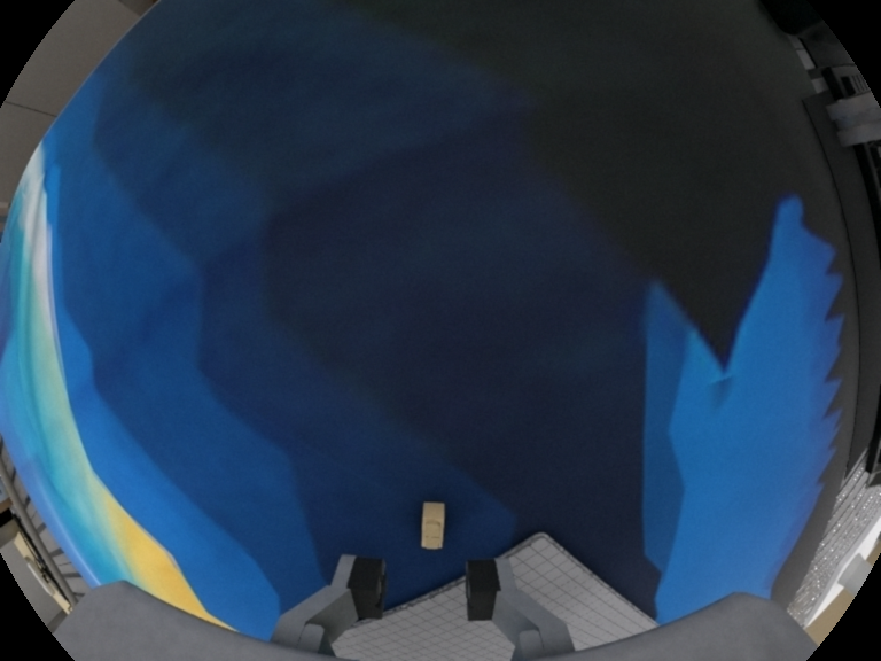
To bring the tool in line with pixel (256, 241), nudge it left.
Relative to the end effector, pixel (455, 303) falls on the right.
The axial distance from the jaws to the small beige toy block is 1.0 cm.
Distance from the fingertips to pixel (820, 297): 24.2 cm.
The approach depth from the fingertips to pixel (256, 241) is about 2.1 cm.
From where the picture was taken, pixel (455, 303) is about 10.7 cm away.
